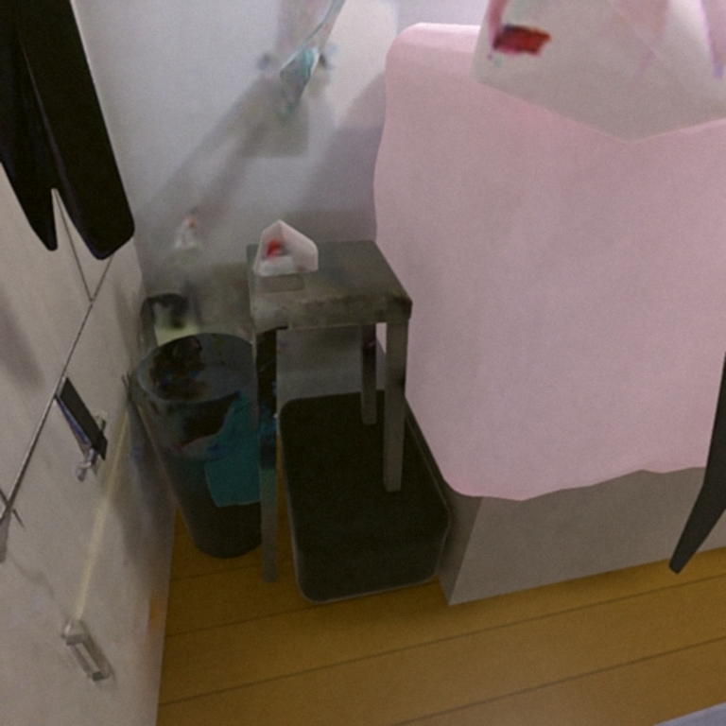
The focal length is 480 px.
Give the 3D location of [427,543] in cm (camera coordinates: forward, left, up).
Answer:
(94.6, -12.9, -35.8)

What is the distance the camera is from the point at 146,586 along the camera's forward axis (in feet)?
2.83

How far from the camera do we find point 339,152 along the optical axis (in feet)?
3.29

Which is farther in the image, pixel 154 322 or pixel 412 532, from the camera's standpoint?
pixel 154 322

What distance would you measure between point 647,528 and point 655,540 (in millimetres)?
75

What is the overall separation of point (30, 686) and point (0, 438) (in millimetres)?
236

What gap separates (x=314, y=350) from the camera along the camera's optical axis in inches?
50.50

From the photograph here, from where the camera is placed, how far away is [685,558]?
0.509 feet

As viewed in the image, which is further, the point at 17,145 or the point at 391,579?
the point at 391,579

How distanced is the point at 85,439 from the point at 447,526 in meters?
0.67

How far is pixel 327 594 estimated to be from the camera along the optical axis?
0.97m

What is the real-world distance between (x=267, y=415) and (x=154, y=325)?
522 mm

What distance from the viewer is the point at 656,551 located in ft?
3.69

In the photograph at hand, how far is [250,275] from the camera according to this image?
0.75 metres

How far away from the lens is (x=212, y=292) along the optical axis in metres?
1.12

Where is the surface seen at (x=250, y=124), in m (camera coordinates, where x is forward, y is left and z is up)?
(0.936, 0.220, 0.470)

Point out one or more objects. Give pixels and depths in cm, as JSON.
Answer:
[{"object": "stool", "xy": [307, 297], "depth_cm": 69.8}, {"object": "white angular container", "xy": [280, 250], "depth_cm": 66.1}, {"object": "bin", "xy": [185, 429], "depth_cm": 81.6}]

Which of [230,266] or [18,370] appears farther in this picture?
[230,266]
